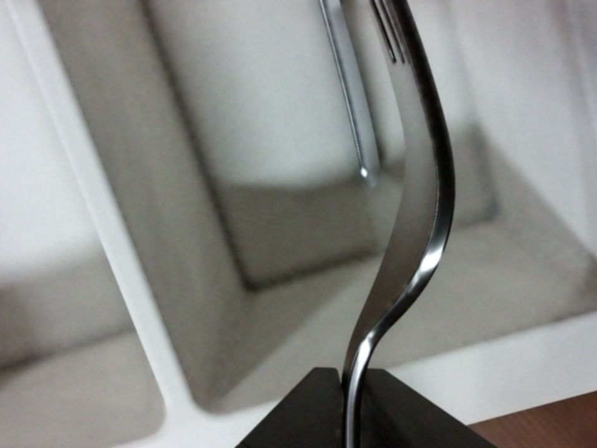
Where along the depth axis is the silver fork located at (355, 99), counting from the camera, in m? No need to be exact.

The silver fork located at (355, 99) sits about 0.16 metres away.

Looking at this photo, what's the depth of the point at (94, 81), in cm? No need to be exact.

I'd say 13 centimetres.

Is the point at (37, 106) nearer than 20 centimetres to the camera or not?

yes

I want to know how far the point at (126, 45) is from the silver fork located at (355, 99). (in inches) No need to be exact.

Just about 2 inches.

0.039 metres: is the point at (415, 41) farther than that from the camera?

yes

